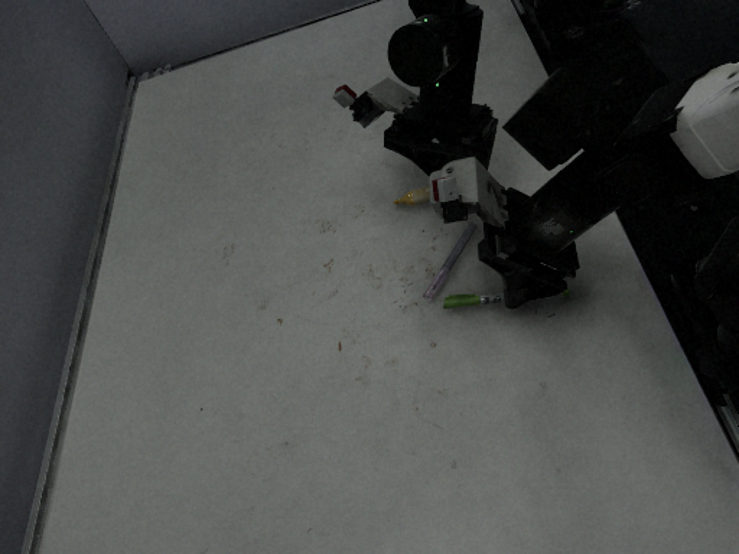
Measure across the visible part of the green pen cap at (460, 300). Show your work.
True size ≈ 3.9 cm
Endpoints: (444, 302), (478, 298)
Size in pixels = √((478 - 444)² + (302 - 298)²) = 34 px
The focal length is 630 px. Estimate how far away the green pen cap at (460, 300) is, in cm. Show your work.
Distance from the camera = focal length × true size / size in pixels = 630 × 3.9 / 34 = 72.3 cm
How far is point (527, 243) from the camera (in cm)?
57.5
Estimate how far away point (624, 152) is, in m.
0.457
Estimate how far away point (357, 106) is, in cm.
70.8
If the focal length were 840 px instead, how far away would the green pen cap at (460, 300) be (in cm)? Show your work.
Distance from the camera = focal length × true size / size in pixels = 840 × 3.9 / 34 = 96.4 cm
